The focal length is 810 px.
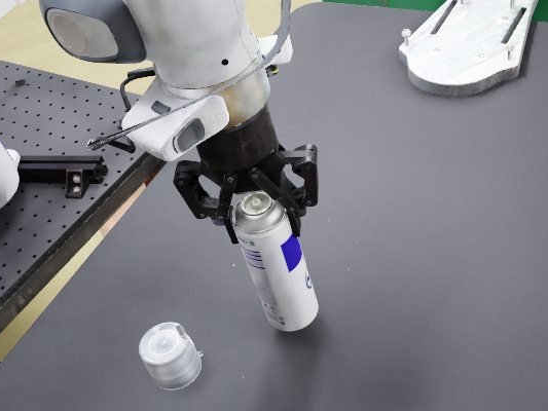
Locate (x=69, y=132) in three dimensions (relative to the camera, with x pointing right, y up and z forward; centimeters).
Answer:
(-32.7, 11.7, 128.5)

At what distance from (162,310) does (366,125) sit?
40.5cm

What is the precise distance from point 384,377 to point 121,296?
36.1cm

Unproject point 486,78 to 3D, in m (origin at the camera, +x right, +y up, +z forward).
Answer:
(0.305, 0.182, 1.157)

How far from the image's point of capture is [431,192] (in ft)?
3.43

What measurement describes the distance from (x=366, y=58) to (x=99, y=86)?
1.482 ft

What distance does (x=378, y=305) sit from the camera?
3.068ft

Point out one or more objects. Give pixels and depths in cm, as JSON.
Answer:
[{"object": "clear cylindrical container", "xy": [175, 365], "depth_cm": 88.5}, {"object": "mounting plate", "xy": [472, 31], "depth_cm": 124.1}]

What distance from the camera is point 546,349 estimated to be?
0.85 metres

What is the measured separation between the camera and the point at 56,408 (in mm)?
928

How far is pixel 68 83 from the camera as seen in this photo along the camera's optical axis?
1391 mm

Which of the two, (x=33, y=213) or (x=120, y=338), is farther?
(x=33, y=213)

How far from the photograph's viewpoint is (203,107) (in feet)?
2.15

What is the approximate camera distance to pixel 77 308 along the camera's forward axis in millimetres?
1032

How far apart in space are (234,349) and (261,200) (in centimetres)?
21.6

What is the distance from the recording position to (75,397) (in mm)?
933

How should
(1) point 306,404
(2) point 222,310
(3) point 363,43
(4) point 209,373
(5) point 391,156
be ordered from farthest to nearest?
(3) point 363,43 → (5) point 391,156 → (2) point 222,310 → (4) point 209,373 → (1) point 306,404
